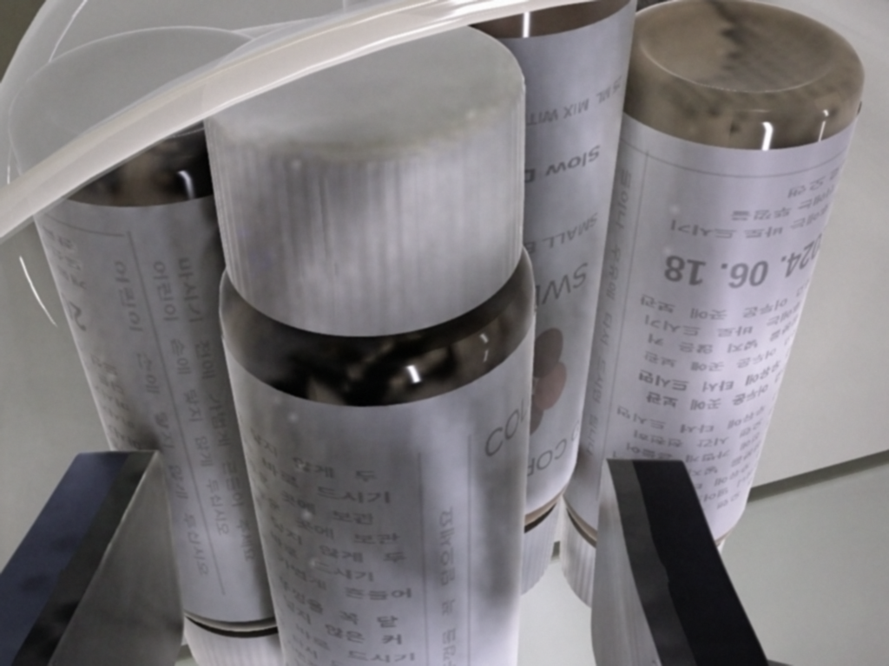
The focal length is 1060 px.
Is the point at [774, 365] further left than the gripper is?
a: No b: Yes

a

displacement to the point at [568, 338], fingertip origin, gripper axes

17 mm to the right, 18 mm up and 6 mm forward.

Looking down the gripper's axis, how far ahead of the tips is the point at [774, 365]?

13 mm.

left/right + up/down from the gripper's centerline to the point at [678, 244]
a: 27 mm to the left and 27 mm down b: 27 mm to the right and 27 mm up c: 27 mm to the right and 27 mm down d: 27 mm to the left and 27 mm up

b

How far in the gripper's pointing direction does the point at [678, 244] lie beyond the fingertips?

6 mm.

